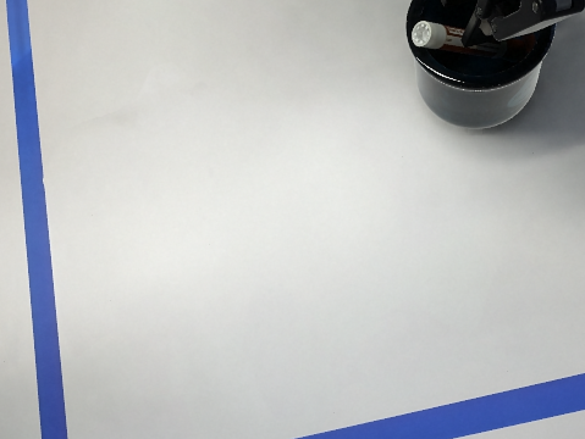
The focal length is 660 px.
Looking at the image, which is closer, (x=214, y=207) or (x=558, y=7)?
(x=558, y=7)

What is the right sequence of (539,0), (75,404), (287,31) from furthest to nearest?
(287,31)
(75,404)
(539,0)

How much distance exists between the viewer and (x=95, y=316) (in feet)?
1.903

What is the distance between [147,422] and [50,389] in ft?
0.307

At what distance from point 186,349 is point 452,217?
0.243m

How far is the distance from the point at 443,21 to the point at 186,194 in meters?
0.264

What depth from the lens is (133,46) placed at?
0.640 metres

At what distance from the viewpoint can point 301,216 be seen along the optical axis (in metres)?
0.561

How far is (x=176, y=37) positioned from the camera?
632mm

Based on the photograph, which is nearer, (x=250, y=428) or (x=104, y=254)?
(x=250, y=428)

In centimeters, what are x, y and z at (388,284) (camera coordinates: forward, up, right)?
(53.1, -5.2, 7.7)

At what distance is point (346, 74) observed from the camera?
0.583 metres

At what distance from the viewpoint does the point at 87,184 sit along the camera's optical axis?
2.014 ft

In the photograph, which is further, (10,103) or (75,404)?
(10,103)

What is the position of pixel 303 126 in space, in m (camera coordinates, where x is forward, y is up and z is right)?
(0.580, 0.082, 0.010)

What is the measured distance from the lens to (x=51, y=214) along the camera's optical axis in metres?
0.614

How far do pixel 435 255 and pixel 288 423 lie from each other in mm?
175

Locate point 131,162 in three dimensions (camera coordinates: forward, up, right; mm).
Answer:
(609, 52, -148)

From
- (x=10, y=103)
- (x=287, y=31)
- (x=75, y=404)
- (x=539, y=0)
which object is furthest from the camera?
(x=10, y=103)

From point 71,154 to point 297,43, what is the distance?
0.237 meters

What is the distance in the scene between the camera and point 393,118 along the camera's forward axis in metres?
0.563

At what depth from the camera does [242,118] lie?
0.595 meters

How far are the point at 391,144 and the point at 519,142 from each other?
0.339 ft
